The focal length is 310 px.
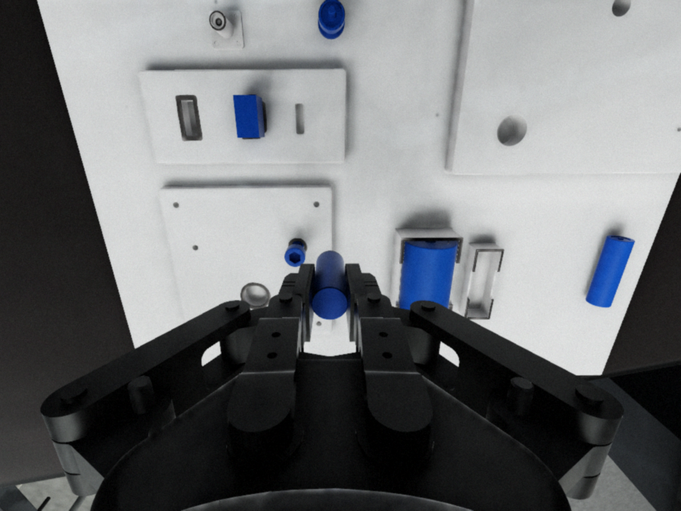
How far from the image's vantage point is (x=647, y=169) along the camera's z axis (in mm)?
198

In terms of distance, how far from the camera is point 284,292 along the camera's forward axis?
5.22 inches

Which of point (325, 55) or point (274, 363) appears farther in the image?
point (325, 55)

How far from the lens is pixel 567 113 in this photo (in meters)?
0.18

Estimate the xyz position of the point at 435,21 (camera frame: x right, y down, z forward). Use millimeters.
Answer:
(52, -129, 176)

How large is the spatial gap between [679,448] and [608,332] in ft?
0.74

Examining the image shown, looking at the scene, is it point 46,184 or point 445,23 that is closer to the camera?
point 445,23

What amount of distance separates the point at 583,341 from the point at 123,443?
1.015 ft

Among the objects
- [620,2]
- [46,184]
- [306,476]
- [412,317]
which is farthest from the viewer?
[46,184]

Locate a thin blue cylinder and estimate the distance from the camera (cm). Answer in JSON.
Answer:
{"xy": [621, 249], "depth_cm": 21.6}

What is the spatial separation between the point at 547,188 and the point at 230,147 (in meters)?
0.20

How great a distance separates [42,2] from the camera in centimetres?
16.3

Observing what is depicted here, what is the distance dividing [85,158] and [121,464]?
0.21m

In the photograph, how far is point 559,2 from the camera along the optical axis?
0.16 metres

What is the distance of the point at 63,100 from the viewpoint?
0.19m

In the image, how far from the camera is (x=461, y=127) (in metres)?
0.18

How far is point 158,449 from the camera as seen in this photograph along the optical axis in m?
0.06

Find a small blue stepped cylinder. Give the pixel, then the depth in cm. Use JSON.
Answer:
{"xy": [330, 20], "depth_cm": 16.2}

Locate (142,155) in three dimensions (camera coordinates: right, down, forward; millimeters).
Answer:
(-126, -63, 193)
